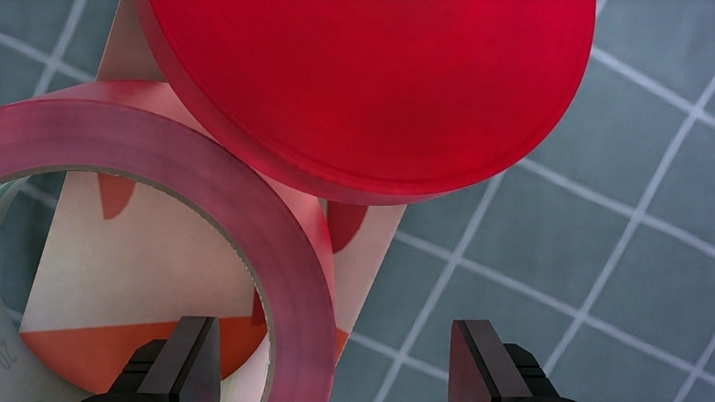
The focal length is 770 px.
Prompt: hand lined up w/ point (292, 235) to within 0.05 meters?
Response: Yes.

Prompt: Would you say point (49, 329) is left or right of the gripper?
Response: left

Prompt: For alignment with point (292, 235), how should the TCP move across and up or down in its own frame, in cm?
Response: left: 0.8, up: 2.7

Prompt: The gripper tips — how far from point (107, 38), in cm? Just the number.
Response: 13.5

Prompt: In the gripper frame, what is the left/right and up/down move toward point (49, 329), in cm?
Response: left: 7.6, down: 1.1

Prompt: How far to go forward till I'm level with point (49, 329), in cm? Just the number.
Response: 5.2

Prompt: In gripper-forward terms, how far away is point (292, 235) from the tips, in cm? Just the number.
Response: 0.5

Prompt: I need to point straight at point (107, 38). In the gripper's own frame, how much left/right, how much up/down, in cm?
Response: left: 6.8, up: 6.5

